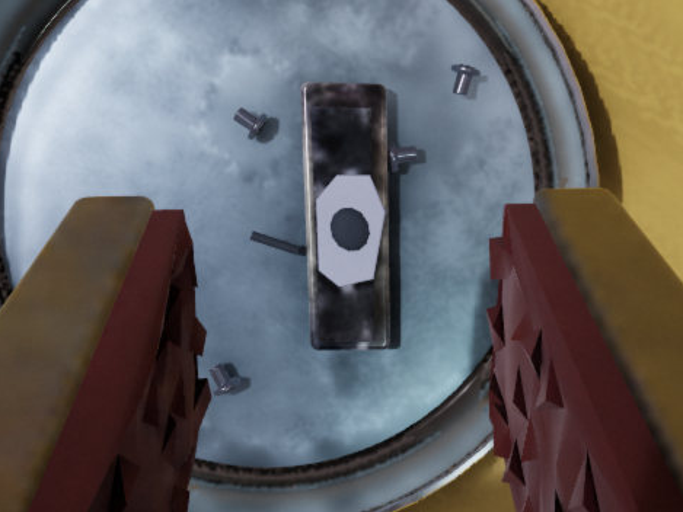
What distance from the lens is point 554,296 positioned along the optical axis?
58 millimetres

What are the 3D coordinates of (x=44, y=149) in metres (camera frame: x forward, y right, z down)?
(0.152, -0.042, -0.015)

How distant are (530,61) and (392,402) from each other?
0.052 meters

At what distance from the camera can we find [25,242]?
153mm

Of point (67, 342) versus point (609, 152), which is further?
point (609, 152)

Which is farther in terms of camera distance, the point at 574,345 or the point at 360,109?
the point at 360,109

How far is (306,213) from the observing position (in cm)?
14.9

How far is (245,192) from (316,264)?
1.5 centimetres

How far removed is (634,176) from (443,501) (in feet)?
0.181

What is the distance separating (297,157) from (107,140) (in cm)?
2.7

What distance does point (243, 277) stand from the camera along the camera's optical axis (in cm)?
15.4

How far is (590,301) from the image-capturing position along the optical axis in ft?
0.187

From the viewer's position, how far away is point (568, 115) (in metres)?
0.141

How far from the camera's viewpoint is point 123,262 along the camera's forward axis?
6.2cm

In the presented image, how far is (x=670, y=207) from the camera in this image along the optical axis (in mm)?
155

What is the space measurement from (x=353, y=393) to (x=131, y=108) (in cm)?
5.2

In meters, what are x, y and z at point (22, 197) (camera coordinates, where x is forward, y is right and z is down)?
(0.153, -0.045, -0.008)

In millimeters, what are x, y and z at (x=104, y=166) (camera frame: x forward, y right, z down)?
(152, -34, -13)

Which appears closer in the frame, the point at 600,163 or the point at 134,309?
the point at 134,309

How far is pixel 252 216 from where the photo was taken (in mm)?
153
